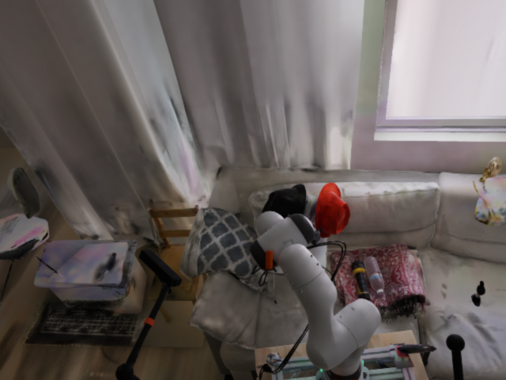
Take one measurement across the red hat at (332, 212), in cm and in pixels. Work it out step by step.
Actual size ≈ 23.0 cm
Edge pixels: (330, 234), (336, 184)
Apparent size = sqrt((336 - 330)^2 + (234 - 184)^2) = 50 px
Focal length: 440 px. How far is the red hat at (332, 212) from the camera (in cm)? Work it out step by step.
Distance from the camera = focal length * actual size / apparent size = 440 * 23.0 / 50 = 202.4 cm
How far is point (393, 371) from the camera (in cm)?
153.2
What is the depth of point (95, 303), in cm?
273.1
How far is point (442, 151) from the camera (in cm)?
221.2
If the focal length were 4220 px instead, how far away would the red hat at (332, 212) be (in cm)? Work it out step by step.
Distance from the camera = focal length * actual size / apparent size = 4220 * 23.0 / 50 = 1941.2 cm
